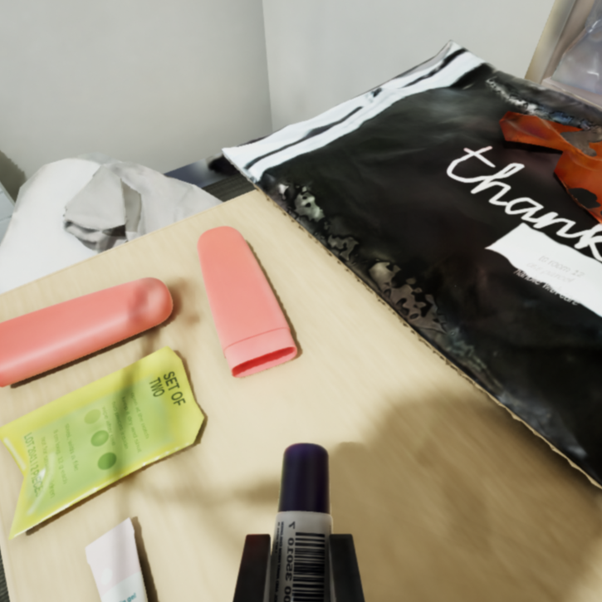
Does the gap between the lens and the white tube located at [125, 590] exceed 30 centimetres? No
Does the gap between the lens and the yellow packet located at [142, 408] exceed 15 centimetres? Yes
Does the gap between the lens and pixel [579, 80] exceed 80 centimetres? No
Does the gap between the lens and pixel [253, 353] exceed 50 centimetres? No
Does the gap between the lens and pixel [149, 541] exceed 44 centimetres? No
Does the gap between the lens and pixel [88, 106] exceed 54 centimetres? Yes
